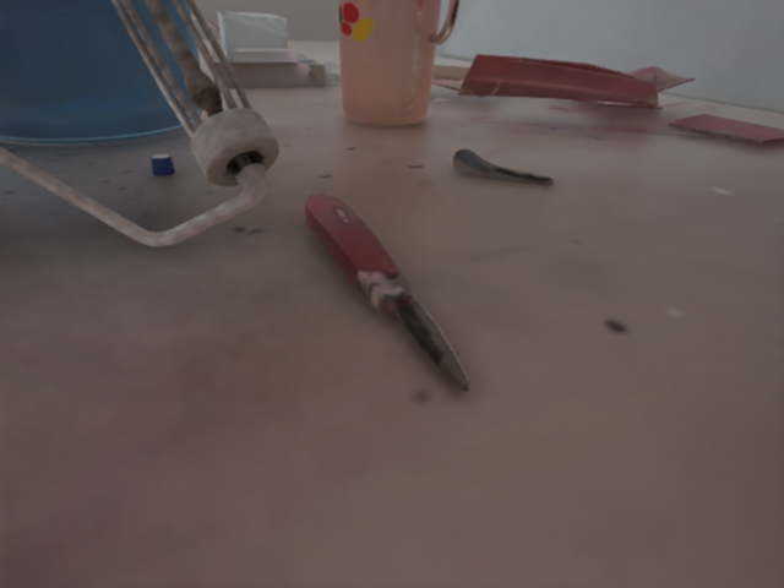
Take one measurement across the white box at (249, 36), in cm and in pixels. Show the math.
Actual size ≈ 12.7 cm
Edges: (220, 36), (286, 36)
Size in the image = 286 - 220 = 66 px
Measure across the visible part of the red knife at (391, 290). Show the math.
Actual size ≈ 2.3 cm
Edges: (372, 306), (406, 279)
Size in the image = √((406 - 372)² + (306 - 279)²) = 43 px
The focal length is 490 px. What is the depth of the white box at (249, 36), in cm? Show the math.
Distance from the camera = focal length · actual size / size in the image = 490 · 12.7 / 66 = 94.3 cm
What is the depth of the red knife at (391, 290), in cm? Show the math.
Distance from the camera = focal length · actual size / size in the image = 490 · 2.3 / 43 = 26.2 cm
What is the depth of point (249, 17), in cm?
95.0
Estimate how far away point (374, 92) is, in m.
0.666
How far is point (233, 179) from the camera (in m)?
0.242
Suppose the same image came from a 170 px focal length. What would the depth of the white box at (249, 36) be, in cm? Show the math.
Distance from the camera = focal length · actual size / size in the image = 170 · 12.7 / 66 = 32.7 cm
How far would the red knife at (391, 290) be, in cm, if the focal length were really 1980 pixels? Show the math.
Distance from the camera = focal length · actual size / size in the image = 1980 · 2.3 / 43 = 105.9 cm
